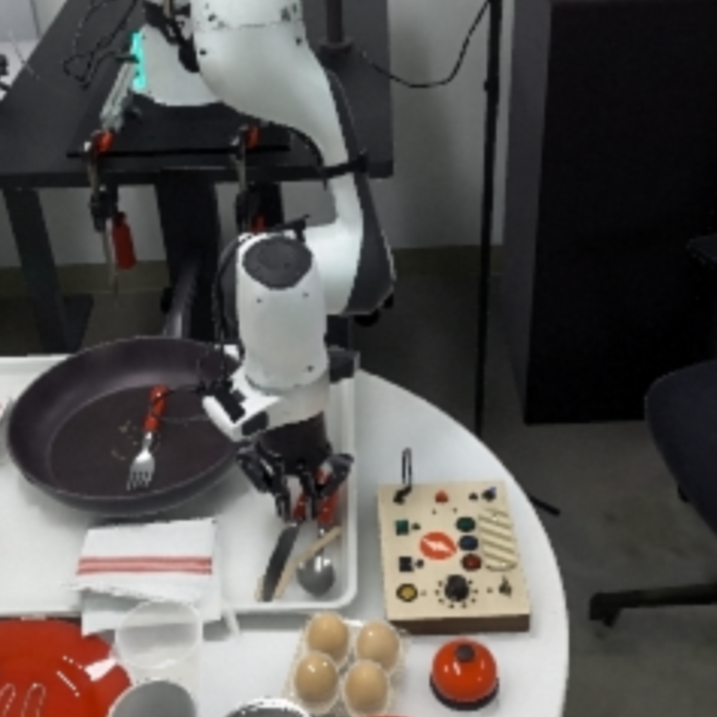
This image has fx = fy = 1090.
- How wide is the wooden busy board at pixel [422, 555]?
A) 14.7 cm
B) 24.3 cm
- A
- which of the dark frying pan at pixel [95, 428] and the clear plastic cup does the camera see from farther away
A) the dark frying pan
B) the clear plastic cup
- A
